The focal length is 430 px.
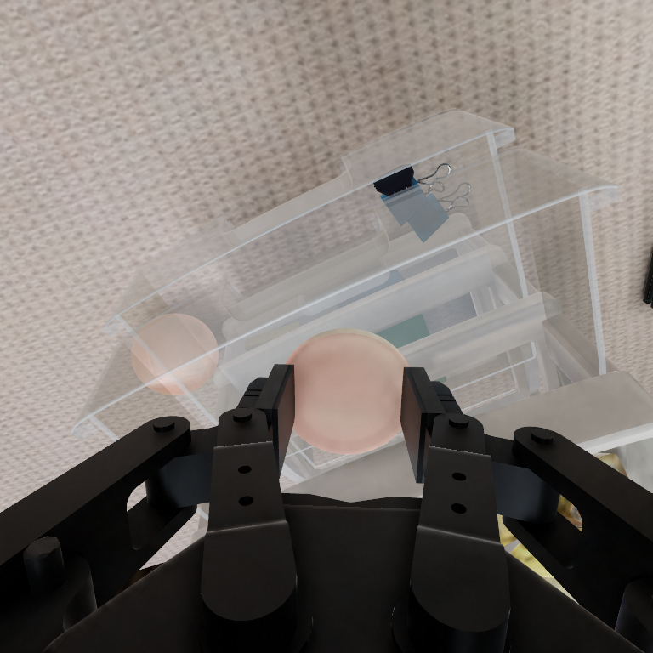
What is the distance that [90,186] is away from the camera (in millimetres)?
289

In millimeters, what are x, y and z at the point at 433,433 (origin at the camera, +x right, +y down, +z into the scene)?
(26, 26, 105)

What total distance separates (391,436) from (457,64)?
0.791 feet

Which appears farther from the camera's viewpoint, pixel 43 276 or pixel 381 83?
pixel 43 276

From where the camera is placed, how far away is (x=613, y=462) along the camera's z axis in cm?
18.2

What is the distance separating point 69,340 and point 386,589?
362 millimetres

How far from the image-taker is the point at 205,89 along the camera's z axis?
26.5cm

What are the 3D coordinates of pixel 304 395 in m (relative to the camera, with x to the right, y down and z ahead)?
(-0.008, 0.025, 0.157)

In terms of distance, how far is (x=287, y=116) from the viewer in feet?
0.912

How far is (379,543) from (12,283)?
1.156 feet

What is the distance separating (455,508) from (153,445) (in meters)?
0.066

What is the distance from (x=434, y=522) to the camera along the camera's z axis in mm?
69

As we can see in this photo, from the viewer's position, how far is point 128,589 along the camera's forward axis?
0.211 feet

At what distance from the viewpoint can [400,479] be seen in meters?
0.175

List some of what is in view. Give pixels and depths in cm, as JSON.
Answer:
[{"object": "pink disc", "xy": [326, 395], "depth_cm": 15.6}]

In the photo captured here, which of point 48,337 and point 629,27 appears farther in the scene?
point 48,337

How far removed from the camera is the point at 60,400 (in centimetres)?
38.5

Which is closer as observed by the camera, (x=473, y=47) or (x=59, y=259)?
(x=473, y=47)
